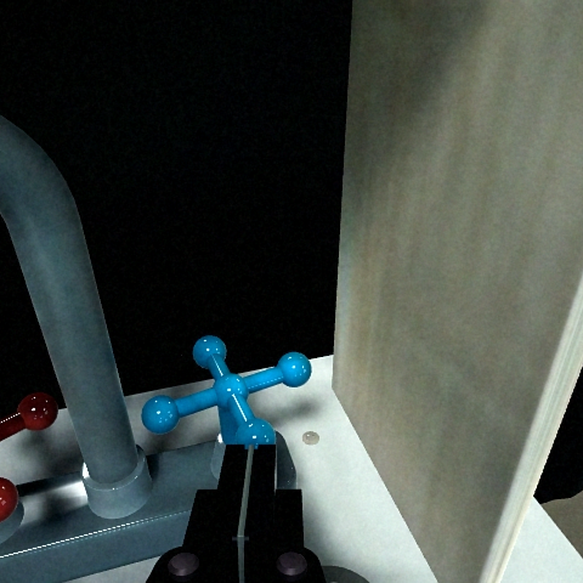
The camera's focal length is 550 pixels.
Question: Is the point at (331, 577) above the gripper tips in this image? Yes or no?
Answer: No.

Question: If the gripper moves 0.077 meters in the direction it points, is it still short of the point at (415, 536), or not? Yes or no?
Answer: No

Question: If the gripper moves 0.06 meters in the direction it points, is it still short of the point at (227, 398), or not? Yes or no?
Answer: No

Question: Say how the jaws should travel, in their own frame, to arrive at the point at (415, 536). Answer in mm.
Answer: Shift 58 millimeters to the right, 44 millimeters down and 34 millimeters forward.

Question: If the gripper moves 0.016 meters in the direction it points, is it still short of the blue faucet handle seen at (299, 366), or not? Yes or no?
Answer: Yes

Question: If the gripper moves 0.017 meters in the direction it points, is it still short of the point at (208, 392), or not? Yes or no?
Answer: Yes

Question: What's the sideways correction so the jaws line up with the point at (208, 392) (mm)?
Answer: 17 millimeters to the left, roughly.

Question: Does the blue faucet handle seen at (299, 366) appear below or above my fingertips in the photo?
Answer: In the photo, the blue faucet handle seen at (299, 366) is above the fingertips.

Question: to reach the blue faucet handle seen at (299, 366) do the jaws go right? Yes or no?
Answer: Yes

